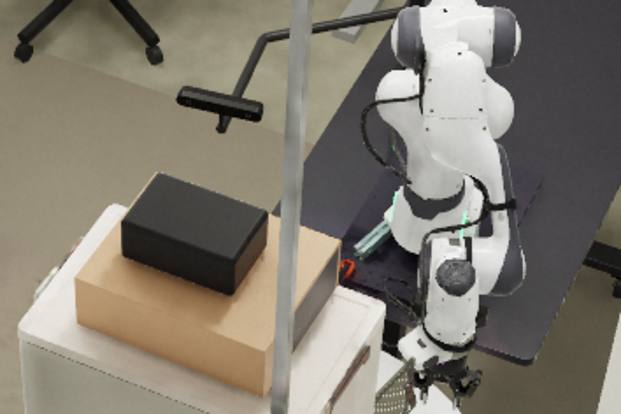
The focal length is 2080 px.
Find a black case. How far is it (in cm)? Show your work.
Position in the image: (190, 220)
Edge pixels: (130, 209), (259, 257)
Span in pixels = √((259 − 130)² + (257 − 209)²) = 138 px
Physical span ≈ 19.8 cm
Distance from the camera = focal length × physical span / span in pixels = 2080 × 19.8 / 138 = 298.4 cm
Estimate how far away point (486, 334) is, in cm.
405.7
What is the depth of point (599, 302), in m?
5.208
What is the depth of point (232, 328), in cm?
291.6
